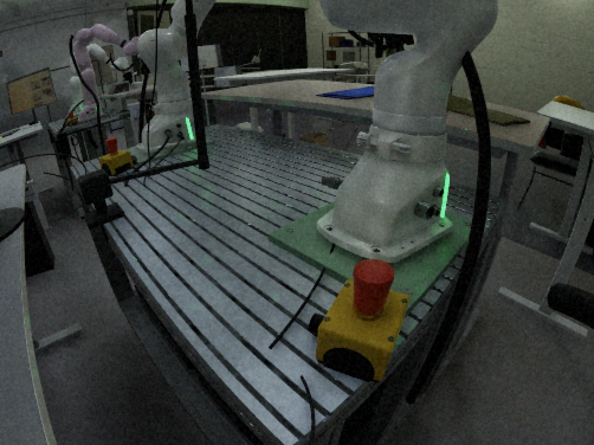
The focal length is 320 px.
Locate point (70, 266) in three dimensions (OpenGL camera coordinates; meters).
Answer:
(-1.380, -0.282, -1.623)

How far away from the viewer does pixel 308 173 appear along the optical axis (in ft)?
2.426

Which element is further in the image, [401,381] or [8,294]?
[401,381]

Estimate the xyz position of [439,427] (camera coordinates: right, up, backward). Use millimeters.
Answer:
(488, -669, -849)

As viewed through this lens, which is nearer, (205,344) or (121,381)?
(205,344)

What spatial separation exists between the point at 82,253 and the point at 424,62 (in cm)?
212.1

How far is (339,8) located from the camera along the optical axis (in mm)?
358

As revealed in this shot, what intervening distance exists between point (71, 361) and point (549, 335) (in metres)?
2.104

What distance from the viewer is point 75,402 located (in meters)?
0.869

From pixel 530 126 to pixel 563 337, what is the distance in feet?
3.624

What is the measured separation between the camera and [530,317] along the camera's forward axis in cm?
121.9

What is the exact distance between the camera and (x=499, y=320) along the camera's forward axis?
4.063 ft

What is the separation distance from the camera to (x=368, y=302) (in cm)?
25.9

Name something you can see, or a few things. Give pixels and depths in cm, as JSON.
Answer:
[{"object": "emergency stop button", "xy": [362, 331], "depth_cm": 26.0}]

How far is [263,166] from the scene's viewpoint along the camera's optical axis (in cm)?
79.3

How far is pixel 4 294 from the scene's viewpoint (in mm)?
288

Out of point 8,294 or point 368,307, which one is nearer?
point 368,307

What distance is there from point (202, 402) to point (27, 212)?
1.502 meters
